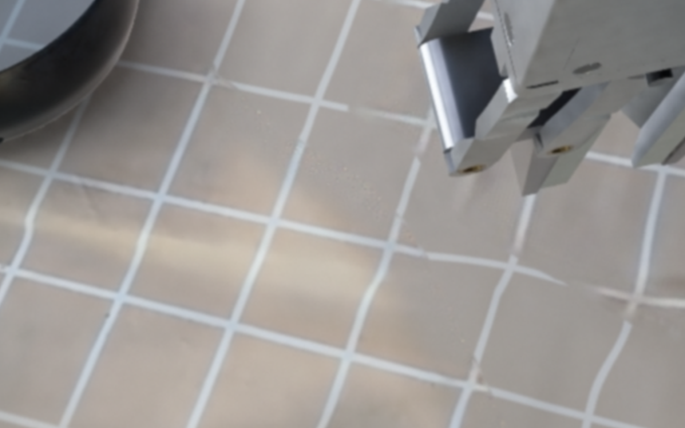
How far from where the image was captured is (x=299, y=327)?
48.6 cm

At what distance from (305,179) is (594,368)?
12.7 cm

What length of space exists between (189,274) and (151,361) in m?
0.035

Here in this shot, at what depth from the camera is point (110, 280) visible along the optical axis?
0.504 m

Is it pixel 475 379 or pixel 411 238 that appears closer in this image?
pixel 475 379

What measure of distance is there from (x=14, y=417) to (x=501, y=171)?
0.190 m

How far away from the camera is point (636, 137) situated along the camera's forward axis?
51.2 centimetres

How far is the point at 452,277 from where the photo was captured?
49.0 cm

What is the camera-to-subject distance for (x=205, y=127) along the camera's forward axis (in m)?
0.534

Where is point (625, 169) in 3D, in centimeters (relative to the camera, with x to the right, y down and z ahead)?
(10.2, -1.6, 50.5)

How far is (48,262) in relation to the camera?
0.510 m

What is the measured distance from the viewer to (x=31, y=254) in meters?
0.513

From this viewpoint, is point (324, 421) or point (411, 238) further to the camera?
point (411, 238)

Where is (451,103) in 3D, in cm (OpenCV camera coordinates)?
(2.2, -2.2, 28.0)

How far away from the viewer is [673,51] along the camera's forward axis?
0.210 metres

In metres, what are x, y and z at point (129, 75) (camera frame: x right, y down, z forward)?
(-0.082, -0.053, 0.550)

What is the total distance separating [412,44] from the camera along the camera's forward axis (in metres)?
0.544

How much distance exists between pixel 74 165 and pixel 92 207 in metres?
0.021

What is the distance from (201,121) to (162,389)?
0.110 metres

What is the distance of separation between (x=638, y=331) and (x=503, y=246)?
56 millimetres
